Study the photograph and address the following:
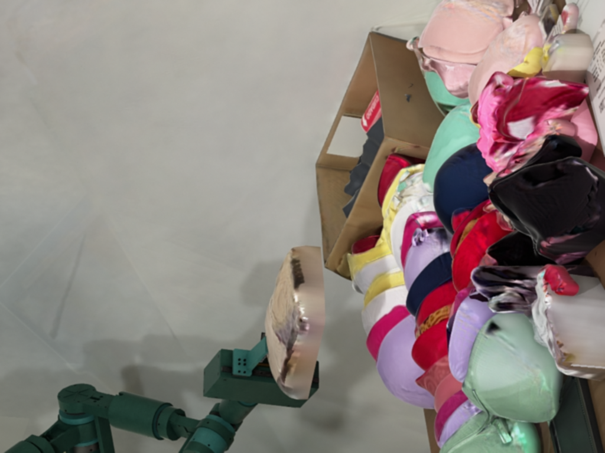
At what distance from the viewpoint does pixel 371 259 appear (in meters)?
3.290

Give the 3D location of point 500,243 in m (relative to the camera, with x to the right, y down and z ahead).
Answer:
(0.256, 0.023, 2.891)

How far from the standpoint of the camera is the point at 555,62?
2851mm

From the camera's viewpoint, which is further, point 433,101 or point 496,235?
point 433,101

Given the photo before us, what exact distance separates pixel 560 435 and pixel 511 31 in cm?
56.8

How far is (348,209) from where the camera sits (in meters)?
3.430

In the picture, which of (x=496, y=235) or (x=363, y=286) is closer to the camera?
(x=496, y=235)

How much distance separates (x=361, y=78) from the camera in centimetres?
343.3

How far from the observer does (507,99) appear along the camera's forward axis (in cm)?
284.4

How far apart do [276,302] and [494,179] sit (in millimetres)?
404

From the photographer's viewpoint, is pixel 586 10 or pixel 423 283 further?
pixel 423 283

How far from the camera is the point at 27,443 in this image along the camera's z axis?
11.353 ft

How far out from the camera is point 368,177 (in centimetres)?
327.8

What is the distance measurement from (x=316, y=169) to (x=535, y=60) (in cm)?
74.4

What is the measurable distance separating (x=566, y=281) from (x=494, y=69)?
41.6 cm

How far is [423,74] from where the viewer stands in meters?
3.298

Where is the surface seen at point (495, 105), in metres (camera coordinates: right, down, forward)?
(0.246, -0.155, 2.849)
